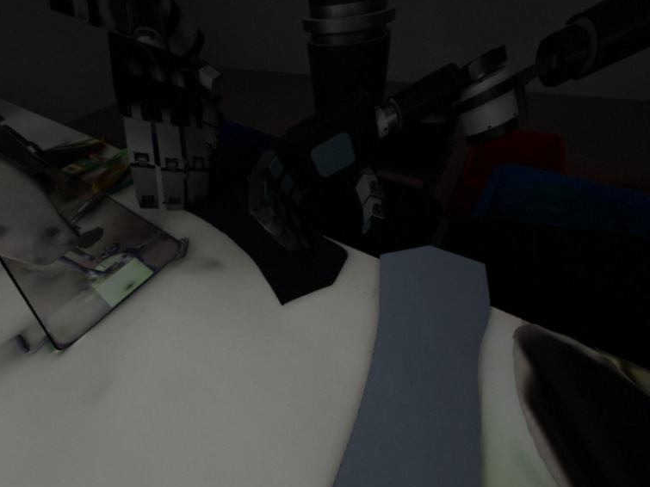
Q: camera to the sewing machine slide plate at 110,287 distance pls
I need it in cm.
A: 30.9
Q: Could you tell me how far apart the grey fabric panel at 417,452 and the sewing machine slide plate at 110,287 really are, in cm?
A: 42.0
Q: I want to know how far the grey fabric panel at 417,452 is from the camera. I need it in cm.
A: 17.1
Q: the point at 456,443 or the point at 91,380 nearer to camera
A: point at 456,443
